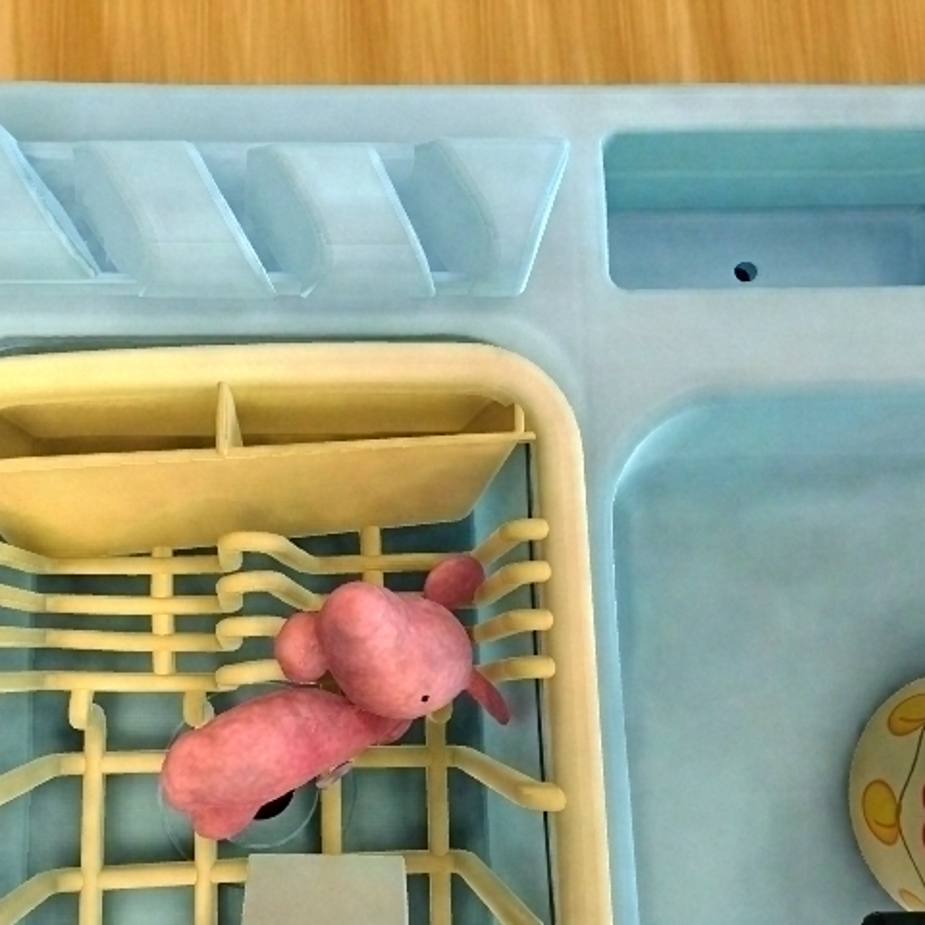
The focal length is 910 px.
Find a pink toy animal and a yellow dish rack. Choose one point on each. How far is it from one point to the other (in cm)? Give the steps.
Pink toy animal: pixel (397, 667), depth ≈ 17.2 cm
Yellow dish rack: pixel (76, 502), depth ≈ 18.3 cm
Gap across the image ≈ 7.1 cm
Depth gap = 18.3 - 17.2 = 1.1 cm
Total distance = sqrt(gap across the image^2 + depth gap^2) = sqrt(7.1^2 + 1.1^2) = 7.2 cm
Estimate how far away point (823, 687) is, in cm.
22.8
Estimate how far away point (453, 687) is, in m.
0.179
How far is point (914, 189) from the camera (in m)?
0.219
